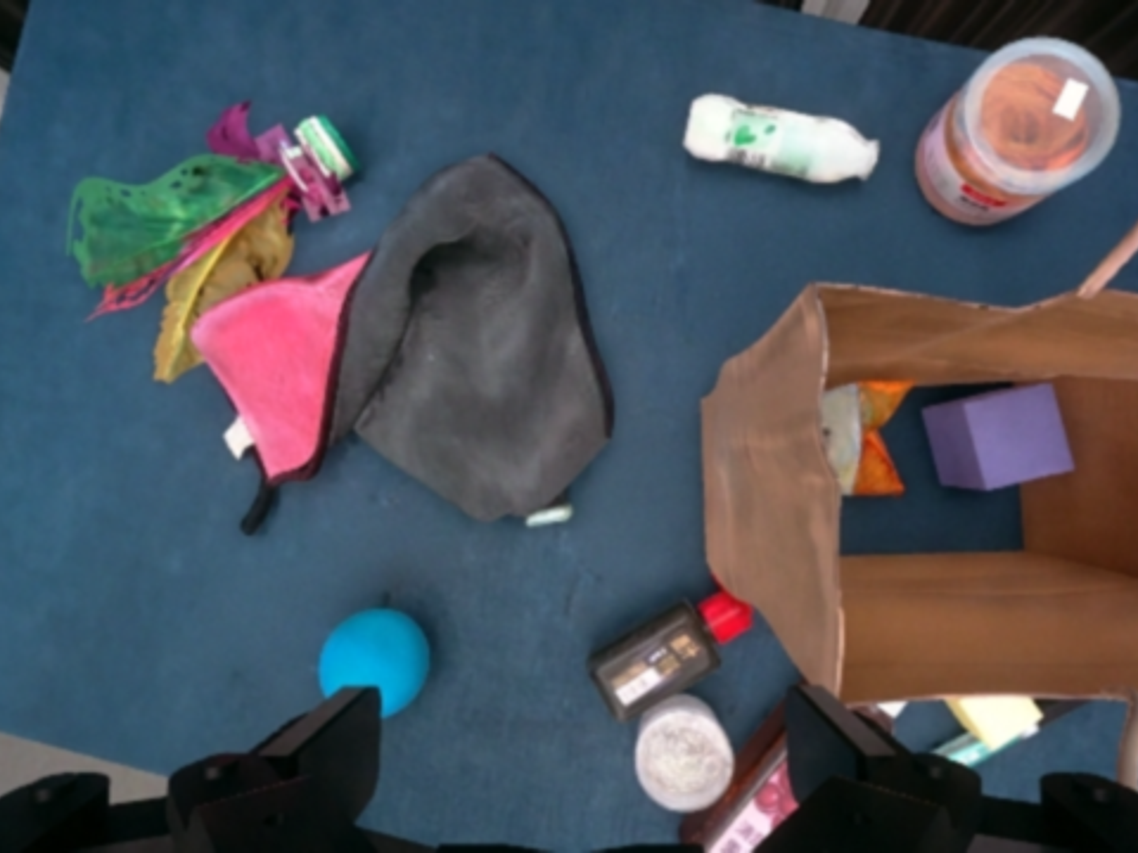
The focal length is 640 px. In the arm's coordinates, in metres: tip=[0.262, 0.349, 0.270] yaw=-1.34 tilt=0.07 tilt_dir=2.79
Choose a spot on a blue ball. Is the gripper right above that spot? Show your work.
Blue ball: at (371, 648)
Going straight down, the gripper lands at: (609, 540)
Gap right in the image ≈ -0.134 m
Gap up in the image ≈ -0.054 m
Image right, in the arm's axes = (cos(yaw), sin(yaw)) = (cos(-1.34), sin(-1.34)) = (0.229, -0.973)
Image up, in the arm's axes = (-sin(yaw), cos(yaw)) = (0.973, 0.229)
Move = gap right × image right + gap up × image up = -0.134 × (0.229, -0.973) + (-0.054) × (0.973, 0.229) = (-0.083, 0.118) m
Target = tip + move = (0.262, 0.349) + (-0.083, 0.118) = (0.179, 0.467) m
Length of the move = √((-0.083)² + 0.118²) = 0.144 m
Lined up (within 0.02 m)? 0.144 ≥ 0.02, so no
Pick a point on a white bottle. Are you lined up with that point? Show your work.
White bottle: at (778, 145)
Going straight down, the gripper lands at: (609, 540)
Gap right in the image ≈ 0.101 m
Gap up in the image ≈ 0.242 m
Image right, in the arm's axes = (cos(yaw), sin(yaw)) = (cos(-1.34), sin(-1.34)) = (0.229, -0.973)
Image up, in the arm's axes = (-sin(yaw), cos(yaw)) = (0.973, 0.229)
Move = gap right × image right + gap up × image up = 0.101 × (0.229, -0.973) + 0.242 × (0.973, 0.229) = (0.259, -0.043) m
Target = tip + move = (0.262, 0.349) + (0.259, -0.043) = (0.521, 0.306) m
Length of the move = √(0.259² + (-0.043)²) = 0.263 m
Lined up (within 0.02 m)? 0.263 ≥ 0.02, so no
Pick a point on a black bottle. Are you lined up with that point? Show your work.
Black bottle: at (622, 671)
Going straight down, the gripper lands at: (609, 540)
Gap right in the image ≈ 0.008 m
Gap up in the image ≈ -0.073 m
Image right, in the arm's axes = (cos(yaw), sin(yaw)) = (cos(-1.34), sin(-1.34)) = (0.229, -0.973)
Image up, in the arm's axes = (-sin(yaw), cos(yaw)) = (0.973, 0.229)
Move = gap right × image right + gap up × image up = 0.008 × (0.229, -0.973) + (-0.073) × (0.973, 0.229) = (-0.069, -0.025) m
Target = tip + move = (0.262, 0.349) + (-0.069, -0.025) = (0.193, 0.324) m
Length of the move = √((-0.069)² + (-0.025)²) = 0.073 m
Lined up (within 0.02 m)? 0.073 ≥ 0.02, so no
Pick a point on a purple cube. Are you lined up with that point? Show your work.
Purple cube: at (987, 422)
Going straight down, the gripper lands at: (609, 540)
Gap right in the image ≈ 0.209 m
Gap up in the image ≈ 0.074 m
Image right, in the arm's axes = (cos(yaw), sin(yaw)) = (cos(-1.34), sin(-1.34)) = (0.229, -0.973)
Image up, in the arm's axes = (-sin(yaw), cos(yaw)) = (0.973, 0.229)
Move = gap right × image right + gap up × image up = 0.209 × (0.229, -0.973) + 0.074 × (0.973, 0.229) = (0.120, -0.186) m
Target = tip + move = (0.262, 0.349) + (0.120, -0.186) = (0.382, 0.163) m
Length of the move = √(0.120² + (-0.186)²) = 0.221 m
Lined up (within 0.02 m)? 0.221 ≥ 0.02, so no
